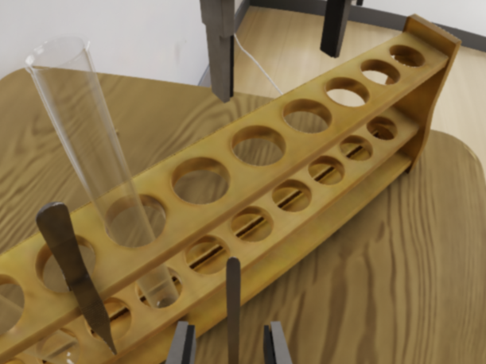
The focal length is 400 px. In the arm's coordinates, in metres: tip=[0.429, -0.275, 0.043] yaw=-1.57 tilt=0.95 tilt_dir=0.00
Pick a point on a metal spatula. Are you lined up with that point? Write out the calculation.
Metal spatula: pixel (232, 284)
Spot straight below the gripper: (229, 362)
Error right in the picture: about 0.001 m
Error up in the picture: about 0.028 m
Picture right, in the arm's axes = (cos(yaw), sin(yaw)) = (cos(-1.57), sin(-1.57)) = (0.001, -1.000)
Picture up, in the arm's axes = (-sin(yaw), cos(yaw)) = (1.000, 0.001)
Move = error right * picture right + error up * picture up = 0.001 * (0.001, -1.000) + 0.028 * (1.000, 0.001) = (0.028, -0.001) m
New position = tip + move = (0.429, -0.275) + (0.028, -0.001) = (0.457, -0.276) m
Length of the move = sqrt(0.028^2 + (-0.001)^2) = 0.028 m
Lined up (within 0.02 m)? 0.028 >= 0.02, so no
